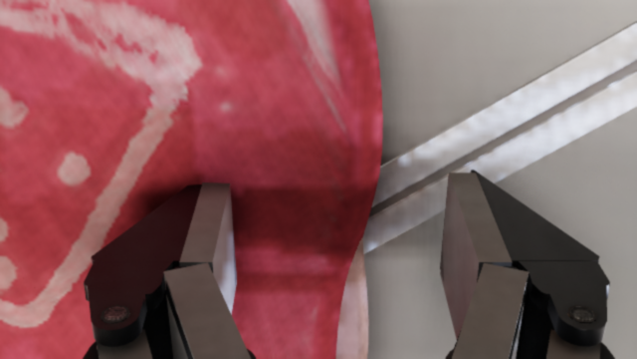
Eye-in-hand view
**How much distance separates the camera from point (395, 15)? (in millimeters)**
~164 millimeters

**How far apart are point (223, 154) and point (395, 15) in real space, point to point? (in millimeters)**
~47 millimeters

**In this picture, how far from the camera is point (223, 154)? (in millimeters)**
~162 millimeters

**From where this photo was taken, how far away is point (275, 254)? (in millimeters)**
~175 millimeters

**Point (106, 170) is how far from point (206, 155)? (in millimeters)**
~21 millimeters

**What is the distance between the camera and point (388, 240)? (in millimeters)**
~187 millimeters

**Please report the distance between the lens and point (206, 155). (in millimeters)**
~163 millimeters

